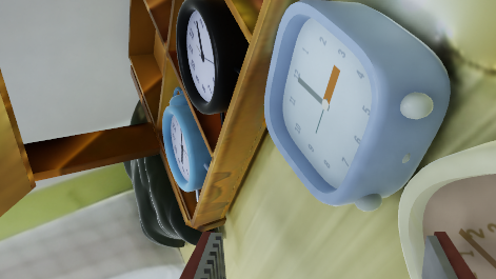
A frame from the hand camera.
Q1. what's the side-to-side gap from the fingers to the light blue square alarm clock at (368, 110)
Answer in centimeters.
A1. right: 2.1

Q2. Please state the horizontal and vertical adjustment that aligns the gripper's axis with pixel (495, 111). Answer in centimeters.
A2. right: 6.9, up: 4.2

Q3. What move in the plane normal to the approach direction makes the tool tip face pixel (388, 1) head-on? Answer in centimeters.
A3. right: 3.4, up: 8.1

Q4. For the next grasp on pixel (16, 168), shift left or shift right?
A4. left

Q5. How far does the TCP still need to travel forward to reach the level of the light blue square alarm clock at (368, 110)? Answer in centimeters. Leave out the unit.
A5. 4.9

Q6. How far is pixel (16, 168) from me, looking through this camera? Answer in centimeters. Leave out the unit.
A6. 34.7

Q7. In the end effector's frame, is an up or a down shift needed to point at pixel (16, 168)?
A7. down

